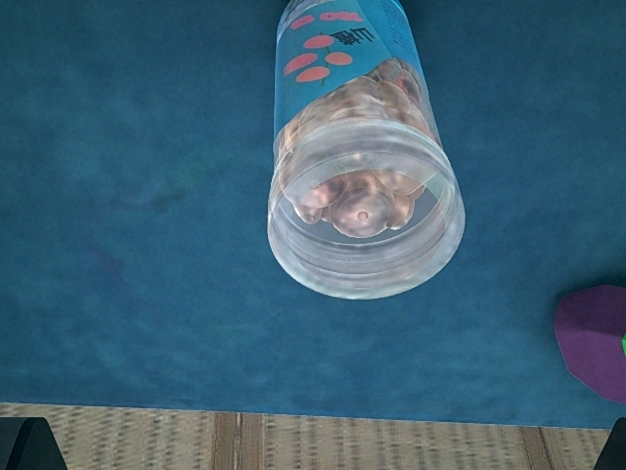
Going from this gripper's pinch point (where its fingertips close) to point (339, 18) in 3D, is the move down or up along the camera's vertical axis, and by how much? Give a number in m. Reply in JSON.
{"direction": "up", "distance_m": 0.099}

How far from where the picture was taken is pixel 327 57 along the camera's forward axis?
0.696 ft

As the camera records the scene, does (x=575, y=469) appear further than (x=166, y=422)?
Yes

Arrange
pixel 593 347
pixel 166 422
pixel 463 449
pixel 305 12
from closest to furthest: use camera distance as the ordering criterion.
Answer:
pixel 305 12 < pixel 593 347 < pixel 166 422 < pixel 463 449

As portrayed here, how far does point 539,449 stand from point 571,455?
0.066 meters

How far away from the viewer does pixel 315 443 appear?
989 millimetres

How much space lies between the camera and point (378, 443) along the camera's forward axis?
40.17 inches

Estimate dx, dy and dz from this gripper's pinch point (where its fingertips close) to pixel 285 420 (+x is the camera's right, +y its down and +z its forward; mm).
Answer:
(-42, 233, 885)

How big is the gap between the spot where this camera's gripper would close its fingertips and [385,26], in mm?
151

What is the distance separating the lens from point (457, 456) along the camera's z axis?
3.430ft

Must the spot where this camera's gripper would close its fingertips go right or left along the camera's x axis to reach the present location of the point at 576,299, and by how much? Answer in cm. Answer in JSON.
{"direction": "right", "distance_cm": 13.1}

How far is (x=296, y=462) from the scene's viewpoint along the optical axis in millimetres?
961

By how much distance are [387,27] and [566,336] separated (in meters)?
0.203

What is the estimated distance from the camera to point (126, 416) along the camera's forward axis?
906 mm

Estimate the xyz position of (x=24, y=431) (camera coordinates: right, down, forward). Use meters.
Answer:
(-0.041, 0.028, 0.100)

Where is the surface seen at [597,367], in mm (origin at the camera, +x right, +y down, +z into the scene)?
(145, 67, 360)

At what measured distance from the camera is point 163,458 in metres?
0.891

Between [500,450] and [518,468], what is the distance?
0.117 feet

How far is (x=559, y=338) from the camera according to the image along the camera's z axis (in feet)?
1.195

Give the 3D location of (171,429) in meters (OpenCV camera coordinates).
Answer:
(-0.184, 0.253, 0.924)

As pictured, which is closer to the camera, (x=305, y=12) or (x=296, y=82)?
(x=296, y=82)

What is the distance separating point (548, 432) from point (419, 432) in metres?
0.234

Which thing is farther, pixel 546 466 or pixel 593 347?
pixel 546 466

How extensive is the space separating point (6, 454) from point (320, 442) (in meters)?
0.934

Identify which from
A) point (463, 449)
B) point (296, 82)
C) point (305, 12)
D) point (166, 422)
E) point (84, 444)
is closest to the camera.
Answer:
point (296, 82)

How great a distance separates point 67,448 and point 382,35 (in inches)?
30.10

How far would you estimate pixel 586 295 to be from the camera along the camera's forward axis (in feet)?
1.170
